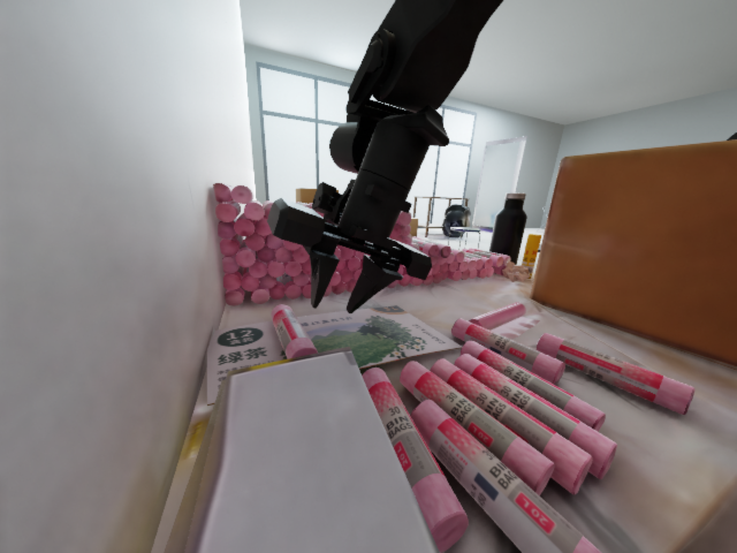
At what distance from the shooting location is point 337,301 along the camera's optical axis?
0.45 m

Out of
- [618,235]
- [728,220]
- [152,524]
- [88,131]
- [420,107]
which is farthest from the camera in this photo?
[618,235]

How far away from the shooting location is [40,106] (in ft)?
0.27

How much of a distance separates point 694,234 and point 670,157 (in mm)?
104

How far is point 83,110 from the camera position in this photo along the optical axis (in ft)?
0.33

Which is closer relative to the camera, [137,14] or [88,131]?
[88,131]

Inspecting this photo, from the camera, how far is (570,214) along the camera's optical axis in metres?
0.42

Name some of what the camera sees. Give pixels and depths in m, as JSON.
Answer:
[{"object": "black bottle", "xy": [503, 242], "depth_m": 0.690}, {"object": "pink roll", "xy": [598, 369], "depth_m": 0.270}]

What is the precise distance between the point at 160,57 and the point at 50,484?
27.0cm

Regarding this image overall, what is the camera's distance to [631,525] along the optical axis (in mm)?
149

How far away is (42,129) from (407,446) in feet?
0.72

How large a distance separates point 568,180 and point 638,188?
8.7 centimetres

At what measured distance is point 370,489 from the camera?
4.14 inches

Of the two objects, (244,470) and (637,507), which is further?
(637,507)

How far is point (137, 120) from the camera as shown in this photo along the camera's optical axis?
5.86 inches

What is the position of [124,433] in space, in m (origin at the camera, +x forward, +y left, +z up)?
(0.113, 0.110, -0.071)

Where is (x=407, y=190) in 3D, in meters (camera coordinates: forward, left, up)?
(0.252, -0.038, 0.086)

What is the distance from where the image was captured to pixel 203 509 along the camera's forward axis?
9.6 centimetres
